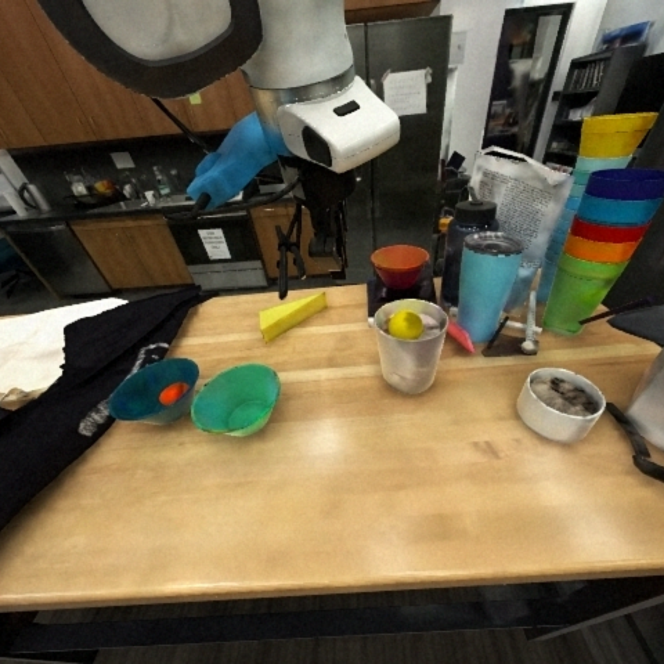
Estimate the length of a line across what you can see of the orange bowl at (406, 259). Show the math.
Real size ≈ 12.2 cm
Opposite edges: (371, 257), (428, 257)
Size in pixels = 428 − 371 = 57 px
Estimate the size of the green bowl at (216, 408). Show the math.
Real size ≈ 11.3 cm
Opposite edges: (194, 399), (276, 399)
Size in pixels = 276 − 194 = 82 px
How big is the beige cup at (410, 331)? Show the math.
Real size ≈ 14.6 cm
Opposite edges: (410, 298), (410, 394)
Size in pixels = 394 − 298 = 96 px
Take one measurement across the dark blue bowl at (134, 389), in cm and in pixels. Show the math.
Real size ≈ 12.1 cm
Opposite edges: (114, 391), (194, 391)
Size in pixels = 194 − 114 = 80 px
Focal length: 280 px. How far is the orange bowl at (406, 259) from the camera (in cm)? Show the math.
Distance = focal length × real size ÷ size in pixels = 280 × 12.2 ÷ 57 = 59.9 cm
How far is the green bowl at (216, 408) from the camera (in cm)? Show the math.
Distance = focal length × real size ÷ size in pixels = 280 × 11.3 ÷ 82 = 38.6 cm
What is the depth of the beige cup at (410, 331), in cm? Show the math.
Distance = focal length × real size ÷ size in pixels = 280 × 14.6 ÷ 96 = 42.6 cm
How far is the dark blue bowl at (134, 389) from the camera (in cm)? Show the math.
Distance = focal length × real size ÷ size in pixels = 280 × 12.1 ÷ 80 = 42.4 cm
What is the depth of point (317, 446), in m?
0.379
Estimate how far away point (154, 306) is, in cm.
68.5
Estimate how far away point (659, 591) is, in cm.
44.7
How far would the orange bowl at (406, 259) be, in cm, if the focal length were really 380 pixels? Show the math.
Distance = focal length × real size ÷ size in pixels = 380 × 12.2 ÷ 57 = 81.3 cm
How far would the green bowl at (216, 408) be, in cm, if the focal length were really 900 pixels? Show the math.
Distance = focal length × real size ÷ size in pixels = 900 × 11.3 ÷ 82 = 124.0 cm
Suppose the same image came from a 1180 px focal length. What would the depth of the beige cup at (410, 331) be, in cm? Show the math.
Distance = focal length × real size ÷ size in pixels = 1180 × 14.6 ÷ 96 = 179.5 cm
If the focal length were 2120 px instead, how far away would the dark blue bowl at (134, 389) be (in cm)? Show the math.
Distance = focal length × real size ÷ size in pixels = 2120 × 12.1 ÷ 80 = 320.6 cm
